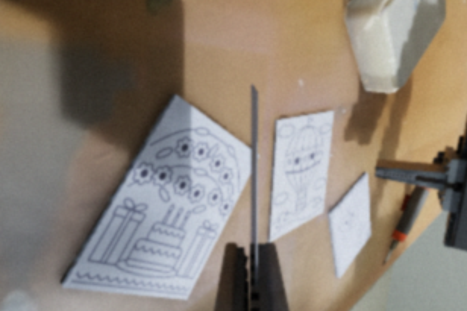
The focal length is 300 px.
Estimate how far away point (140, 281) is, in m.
0.192
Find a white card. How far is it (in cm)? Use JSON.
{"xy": [351, 213], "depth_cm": 39.6}
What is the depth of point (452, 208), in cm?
29.8
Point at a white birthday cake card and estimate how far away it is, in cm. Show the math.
Pixel: (156, 210)
Endpoints: (123, 294), (222, 127)
Size in the image = √((222 - 123)² + (294 - 127)²) = 194 px
Actual size ≈ 12.2 cm
Distance from the camera = focal length · actual size / size in the image = 300 · 12.2 / 194 = 18.9 cm
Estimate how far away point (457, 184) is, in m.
0.295
